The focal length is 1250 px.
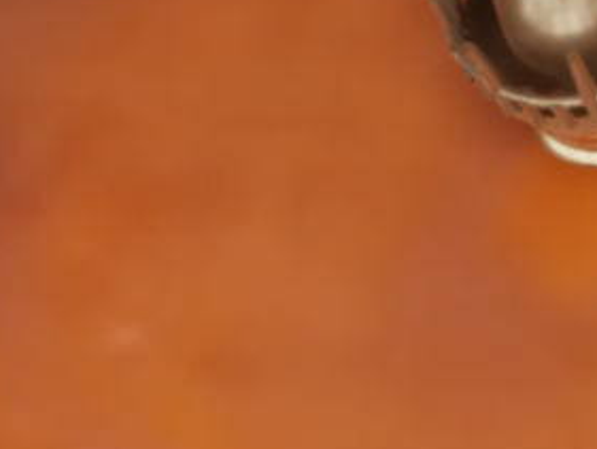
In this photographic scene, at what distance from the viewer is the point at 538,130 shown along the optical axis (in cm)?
17.4

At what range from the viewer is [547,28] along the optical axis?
144mm

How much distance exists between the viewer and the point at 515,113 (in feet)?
0.504

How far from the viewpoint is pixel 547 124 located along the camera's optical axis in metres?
0.153

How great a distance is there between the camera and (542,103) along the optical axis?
0.145m

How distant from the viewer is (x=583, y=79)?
0.138 meters

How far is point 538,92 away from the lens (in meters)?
0.152

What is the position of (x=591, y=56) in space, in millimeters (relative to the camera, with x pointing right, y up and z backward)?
(35, 20, -147)

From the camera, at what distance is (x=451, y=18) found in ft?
0.500

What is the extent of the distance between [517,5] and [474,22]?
0.014 meters

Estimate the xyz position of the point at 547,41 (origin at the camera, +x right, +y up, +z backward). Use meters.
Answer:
(0.029, 0.021, -0.145)

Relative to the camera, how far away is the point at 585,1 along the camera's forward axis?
0.463ft

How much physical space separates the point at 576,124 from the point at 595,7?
0.051 feet

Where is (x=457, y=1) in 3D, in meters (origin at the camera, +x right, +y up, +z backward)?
(0.020, 0.028, -0.156)
